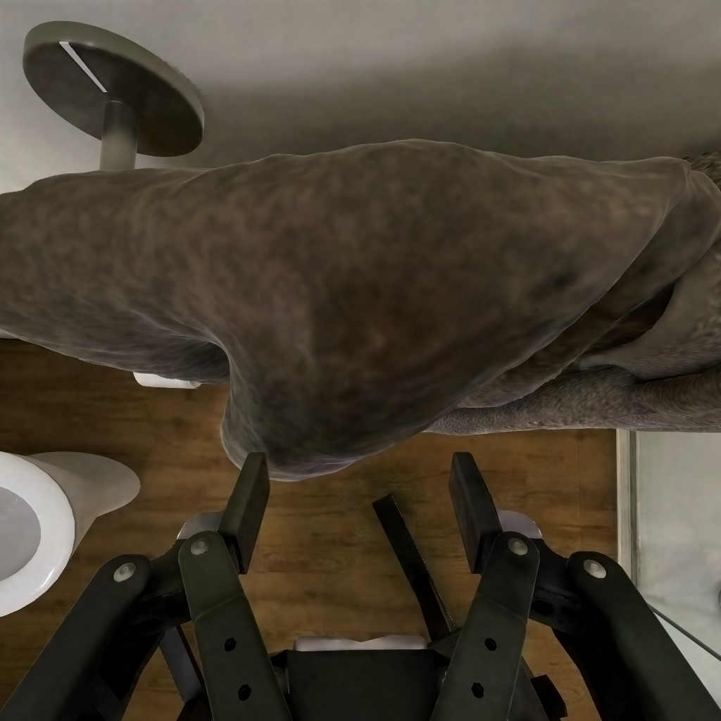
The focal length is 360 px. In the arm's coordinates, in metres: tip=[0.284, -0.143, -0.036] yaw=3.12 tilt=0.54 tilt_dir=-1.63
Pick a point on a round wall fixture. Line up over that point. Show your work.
Round wall fixture: at (56, 58)
Going straight down, the gripper lands at: (359, 446)
Offset right in the image ≈ -0.097 m
Offset up in the image ≈ 0.134 m
Image right, in the arm's axes = (cos(yaw), sin(yaw)) = (cos(3.12), sin(3.12)) = (-1.000, 0.022)
Image up, in the arm's axes = (-sin(yaw), cos(yaw)) = (-0.022, -1.000)
Move = offset right · image right + offset up · image up = -0.097 · (-1.000, 0.022) + 0.134 · (-0.022, -1.000) = (0.094, -0.136) m
Goal = tip + move = (0.284, -0.143) + (0.094, -0.136) = (0.378, -0.279) m
Length of the move = √(0.094² + (-0.136)²) = 0.165 m
Lined up already (within 0.02 m)? 0.165 ≥ 0.02, so no
